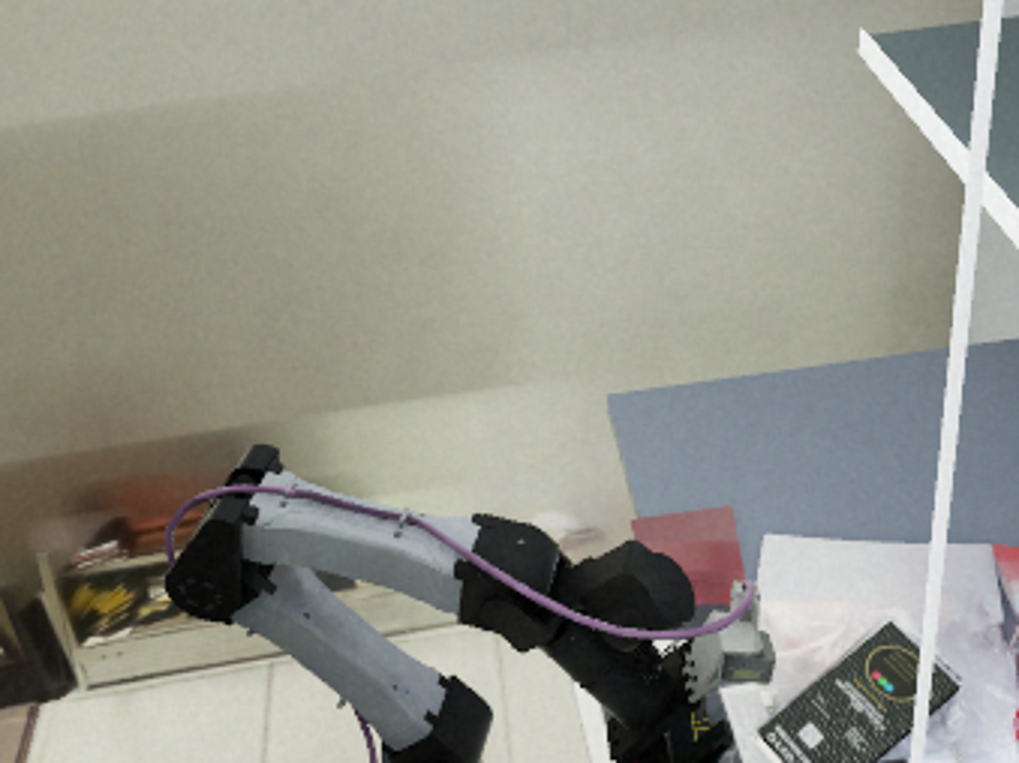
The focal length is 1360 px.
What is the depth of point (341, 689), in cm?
116.0
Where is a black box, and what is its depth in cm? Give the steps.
Position in the image: (861, 710)
Edges: (821, 676), (885, 753)
Apparent size = sqrt((885 - 821)^2 + (753 - 676)^2) = 100 px
Physical size: about 9.1 cm
Distance = focal length * physical size / apparent size = 1360 * 9.1 / 100 = 123.8 cm
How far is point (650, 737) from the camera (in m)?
1.065
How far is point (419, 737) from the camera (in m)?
1.156
